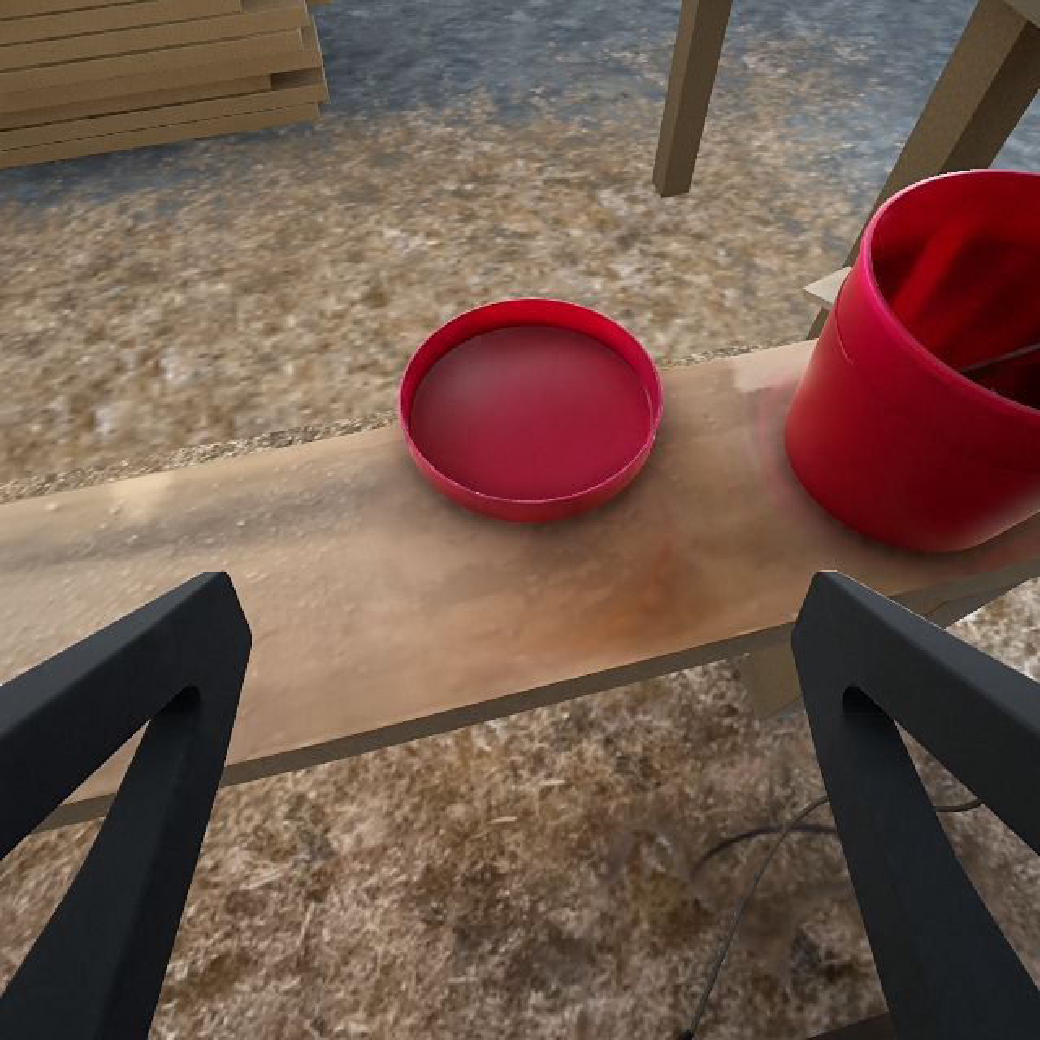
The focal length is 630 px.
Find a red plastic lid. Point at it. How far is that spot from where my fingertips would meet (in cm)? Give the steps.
Where the fingertips would meet: pixel (521, 604), depth ≈ 8.8 cm
Red plastic lid: pixel (540, 408), depth ≈ 29.7 cm
Forward = object depth − fingertip depth = 29.7 − 8.8 = 20.9 cm
Right of the fingertips ≈ 0.9 cm
Down from the fingertips ≈ -6.5 cm
Total distance = √(forward² + right² + down²) = √(20.9² + 0.9² + (-6.5)²) = 21.9 cm
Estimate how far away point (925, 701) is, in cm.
6.2
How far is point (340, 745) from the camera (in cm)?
24.0
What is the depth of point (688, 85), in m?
1.273
